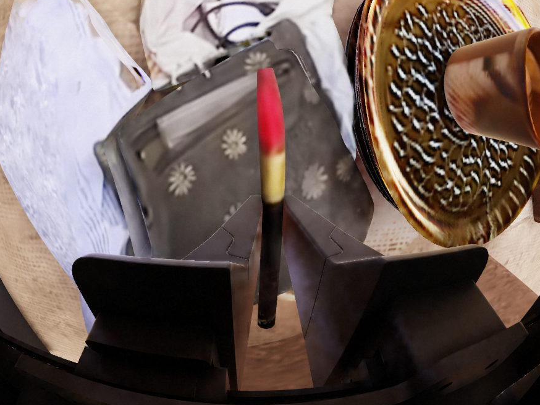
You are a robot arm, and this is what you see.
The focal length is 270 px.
- how far left right up down to get on the small brown cup at (484, 85)
In millimetres, please. Format: JSON Count right and up as positive.
- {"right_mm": 109, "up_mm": 63}
- How far is the small brown cup at (484, 85) in front of your fingers, counting only the gripper's forward direction in millimetres? Format: JSON
- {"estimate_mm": 6}
